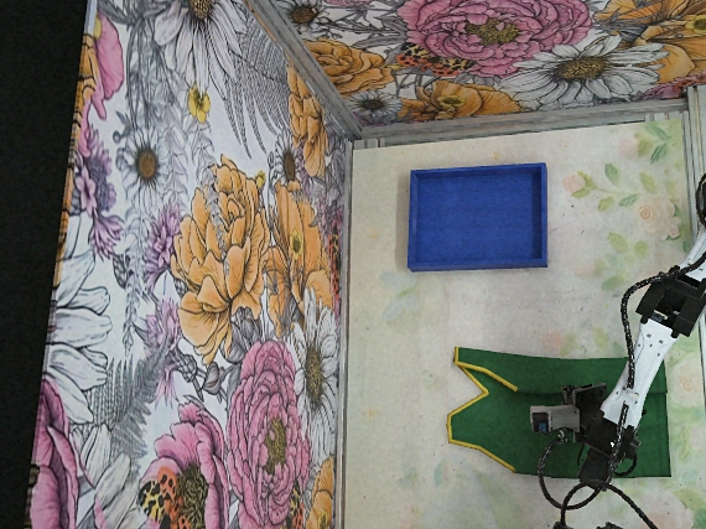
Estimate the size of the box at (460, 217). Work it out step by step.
Actual size: about 28.8 cm
Edges: (408, 219), (547, 215)
Size in pixels = sqrt((547 - 408)^2 + (219 - 215)^2) = 139 px
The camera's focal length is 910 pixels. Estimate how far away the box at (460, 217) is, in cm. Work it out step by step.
Depth = focal length * actual size / size in pixels = 910 * 28.8 / 139 = 188.5 cm
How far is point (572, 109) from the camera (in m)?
1.969
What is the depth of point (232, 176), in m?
1.440
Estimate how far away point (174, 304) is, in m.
1.237
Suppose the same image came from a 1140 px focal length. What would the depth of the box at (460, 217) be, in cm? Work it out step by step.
Depth = focal length * actual size / size in pixels = 1140 * 28.8 / 139 = 236.2 cm
